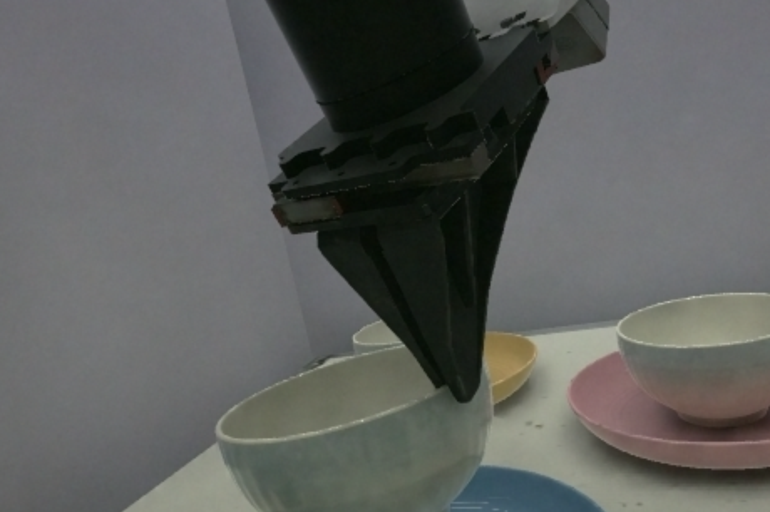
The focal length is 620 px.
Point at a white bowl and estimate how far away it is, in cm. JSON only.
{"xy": [407, 447], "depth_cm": 21.4}
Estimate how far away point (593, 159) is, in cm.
68.2
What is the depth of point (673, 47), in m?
0.633
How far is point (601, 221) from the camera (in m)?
0.694
